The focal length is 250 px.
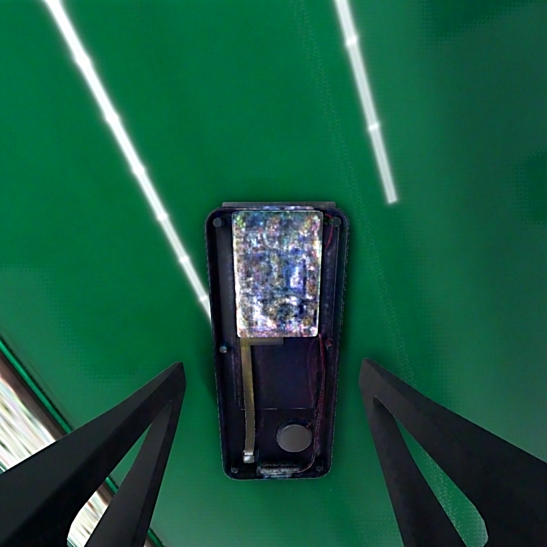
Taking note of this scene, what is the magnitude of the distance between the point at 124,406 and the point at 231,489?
11.4 centimetres

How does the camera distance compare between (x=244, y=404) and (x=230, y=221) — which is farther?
(x=244, y=404)

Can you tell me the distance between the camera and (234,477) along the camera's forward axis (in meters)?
0.130

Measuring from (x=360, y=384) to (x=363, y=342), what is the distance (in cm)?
2.0

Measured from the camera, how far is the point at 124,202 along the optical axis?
0.333ft

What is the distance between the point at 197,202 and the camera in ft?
0.335

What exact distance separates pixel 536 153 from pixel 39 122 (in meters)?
0.190

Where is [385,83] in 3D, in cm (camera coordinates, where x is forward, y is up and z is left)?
(9.2, 6.9, -4.1)

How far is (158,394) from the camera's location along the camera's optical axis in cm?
8.5

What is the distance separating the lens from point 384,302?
0.379ft

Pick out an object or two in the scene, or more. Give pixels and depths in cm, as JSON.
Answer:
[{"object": "opened phone housing", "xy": [259, 366], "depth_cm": 11.5}]

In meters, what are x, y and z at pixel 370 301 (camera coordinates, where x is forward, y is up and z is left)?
(0.115, -0.013, -0.044)

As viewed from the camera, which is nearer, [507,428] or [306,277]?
[306,277]

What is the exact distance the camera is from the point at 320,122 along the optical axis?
0.095 metres

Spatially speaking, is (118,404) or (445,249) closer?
(118,404)

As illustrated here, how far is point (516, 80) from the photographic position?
0.304ft

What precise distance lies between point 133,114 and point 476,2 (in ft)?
0.412

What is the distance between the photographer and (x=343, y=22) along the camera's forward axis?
8.7 cm
